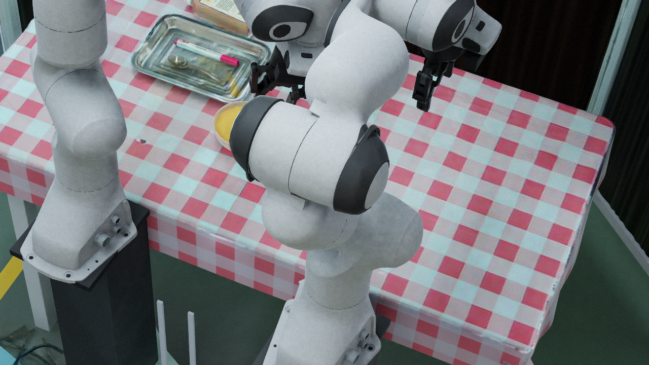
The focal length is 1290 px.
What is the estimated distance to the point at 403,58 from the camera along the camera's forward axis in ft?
5.754

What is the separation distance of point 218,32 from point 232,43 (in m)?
0.036

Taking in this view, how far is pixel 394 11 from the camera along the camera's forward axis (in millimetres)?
1944

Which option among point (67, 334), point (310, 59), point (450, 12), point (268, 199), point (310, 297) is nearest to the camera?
point (268, 199)

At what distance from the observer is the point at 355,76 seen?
5.456 feet

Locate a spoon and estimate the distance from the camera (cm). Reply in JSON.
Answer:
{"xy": [178, 60], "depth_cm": 266.3}

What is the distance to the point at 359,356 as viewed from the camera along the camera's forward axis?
2185 mm

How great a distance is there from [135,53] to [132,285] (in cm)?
47.8

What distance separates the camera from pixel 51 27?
195.0cm

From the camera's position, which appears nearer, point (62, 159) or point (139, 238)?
point (62, 159)

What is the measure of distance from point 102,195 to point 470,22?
0.718 meters

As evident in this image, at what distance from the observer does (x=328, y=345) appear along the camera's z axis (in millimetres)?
2150

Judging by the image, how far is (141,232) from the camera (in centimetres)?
245.7

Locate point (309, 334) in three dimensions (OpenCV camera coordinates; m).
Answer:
(-0.026, 0.255, 2.154)

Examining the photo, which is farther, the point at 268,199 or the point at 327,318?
the point at 327,318

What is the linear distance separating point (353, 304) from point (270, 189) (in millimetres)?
459

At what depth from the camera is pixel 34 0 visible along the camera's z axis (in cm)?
194.6

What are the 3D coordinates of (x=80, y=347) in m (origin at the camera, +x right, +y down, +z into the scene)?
(-0.504, 0.340, 2.658)
